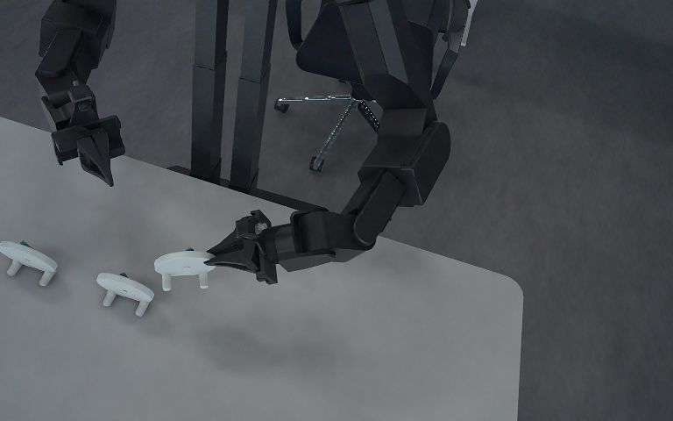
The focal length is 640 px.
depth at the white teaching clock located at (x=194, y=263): 96.4 centimetres.
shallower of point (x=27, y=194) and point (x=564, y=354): Point (x=27, y=194).
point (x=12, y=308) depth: 102.4 centimetres.
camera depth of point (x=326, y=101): 253.1 centimetres.
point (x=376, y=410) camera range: 102.1 centimetres.
